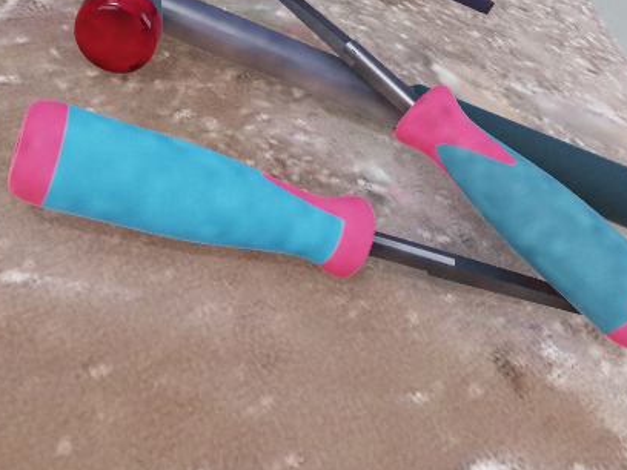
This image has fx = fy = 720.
What is the Euclidean distance between the point at <129, 25> and the point at <211, 218>?
A. 5 centimetres
B. 9 centimetres
C. 2 centimetres
D. 1 centimetre
B. 9 centimetres
please estimate depth for the point at <129, 25>
A. 12 centimetres
B. 26 centimetres
B. 26 centimetres
How much distance separates the camera from the red faced mallet seen at <131, 36>?
A. 77 centimetres
B. 26 centimetres
C. 45 centimetres
B. 26 centimetres
How much distance lies between the point at <125, 175> and the red faced mallet seen at <131, 36>, point to point?
A. 5 centimetres
B. 3 centimetres
C. 9 centimetres
C. 9 centimetres
I'd like the distance from the camera to the point at <558, 298>.
A. 18 centimetres
B. 29 centimetres
B. 29 centimetres
What's the distance between the point at <401, 140> and the point at <391, 241>?
A. 4 centimetres
B. 6 centimetres
B. 6 centimetres
